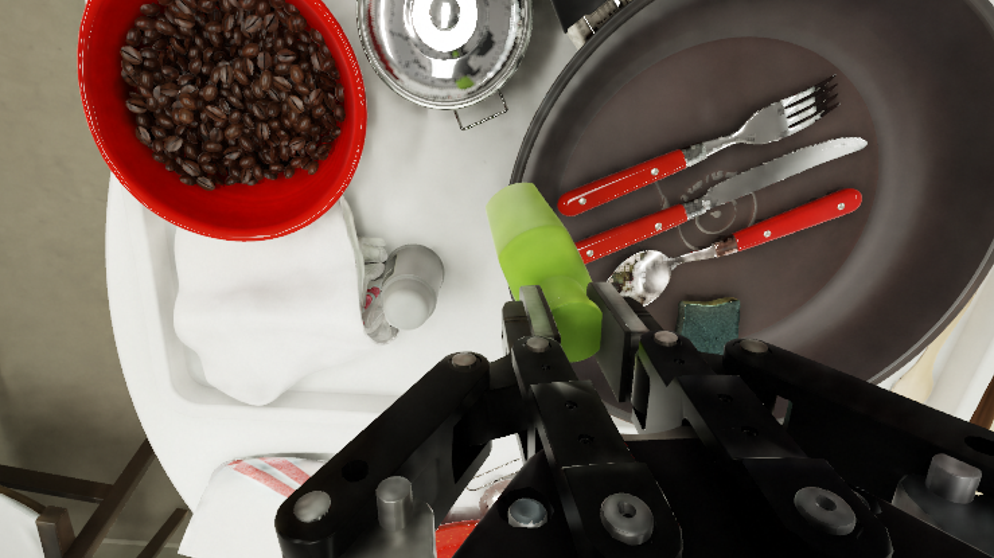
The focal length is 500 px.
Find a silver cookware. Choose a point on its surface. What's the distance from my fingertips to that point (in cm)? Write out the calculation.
Where the fingertips would meet: at (562, 312), depth ≈ 16.7 cm
Silver cookware: at (456, 36), depth ≈ 27.4 cm
Forward = object depth - fingertip depth = 27.4 - 16.7 = 10.7 cm
Right of the fingertips ≈ -3.5 cm
Down from the fingertips ≈ -14.3 cm
Total distance = √(forward² + right² + down²) = √(10.7² + (-3.5)² + (-14.3)²) = 18.2 cm
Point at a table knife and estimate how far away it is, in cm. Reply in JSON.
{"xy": [744, 182], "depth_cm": 34.5}
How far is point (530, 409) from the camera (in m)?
0.10
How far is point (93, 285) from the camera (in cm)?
118.7
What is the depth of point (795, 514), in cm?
6.5
